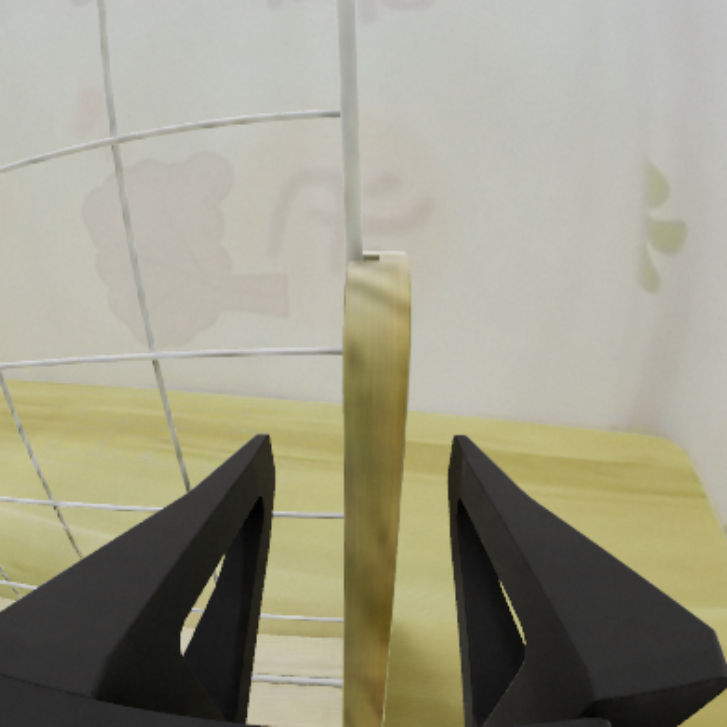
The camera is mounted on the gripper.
(1) Tell me the distance from the viewpoint to the spot at pixel (307, 553). I need it in millimeters.
Solution: Looking through the camera, the spot at pixel (307, 553) is about 284mm away.
(2) Next, the distance between the wire grid panel at (352, 160) and the spot at pixel (374, 283). I need it in millimeters.
Solution: The spot at pixel (374, 283) lies at a distance from the wire grid panel at (352, 160) of about 24mm.
(3) Give the depth of the wire grid panel at (352, 160) relative to the camera. I need it in millimeters.
Solution: The estimated depth of the wire grid panel at (352, 160) from the camera is 92mm.
(4) how far away is the spot at pixel (437, 489) from the camera in this shot
I need it in millimeters.
Solution: The distance between the lens and the spot at pixel (437, 489) is 335mm.
(5) How much distance separates the camera from the spot at pixel (568, 441), in millimeters?
Solution: The distance between the lens and the spot at pixel (568, 441) is 385mm.
(6) Hey, which is nearer the camera, the spot at pixel (475, 556) or the spot at pixel (216, 409)?
Solution: From the camera's viewpoint, the closer of the spot at pixel (475, 556) and the spot at pixel (216, 409) is the spot at pixel (475, 556).
(7) how far away is the spot at pixel (348, 527) from the camera in this shot
I need it in millimeters.
Solution: The distance between the lens and the spot at pixel (348, 527) is 105mm.
